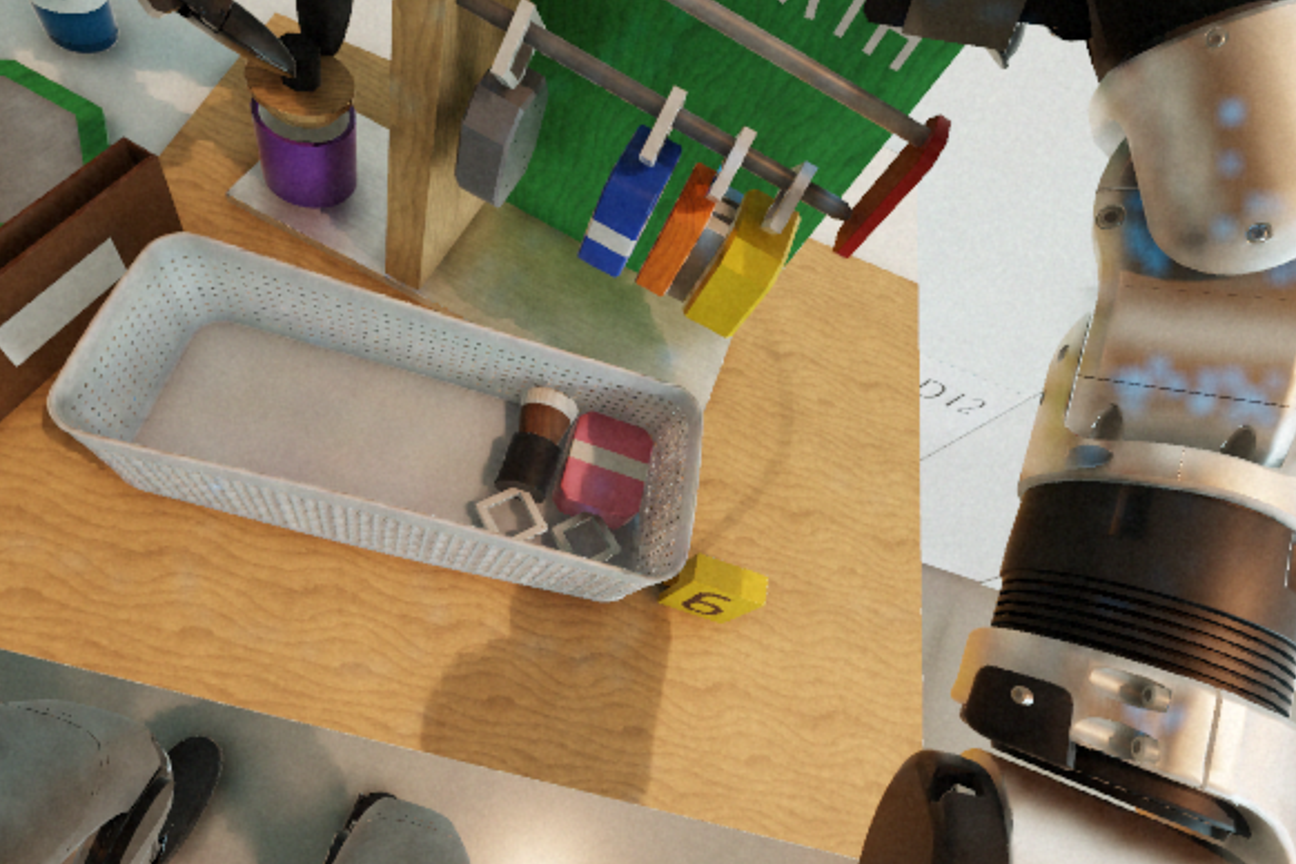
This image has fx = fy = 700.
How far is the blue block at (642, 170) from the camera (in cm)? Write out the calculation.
Real size ≈ 7.8 cm
Edge pixels: (594, 266), (683, 89)
Size in the image = √((683 − 594)² + (266 − 89)²) = 198 px
Distance from the camera = focal length × real size ÷ size in the image = 700 × 7.8 ÷ 198 = 27.6 cm
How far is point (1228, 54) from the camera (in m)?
0.15
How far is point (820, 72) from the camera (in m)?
0.22
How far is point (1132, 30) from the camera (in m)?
0.17
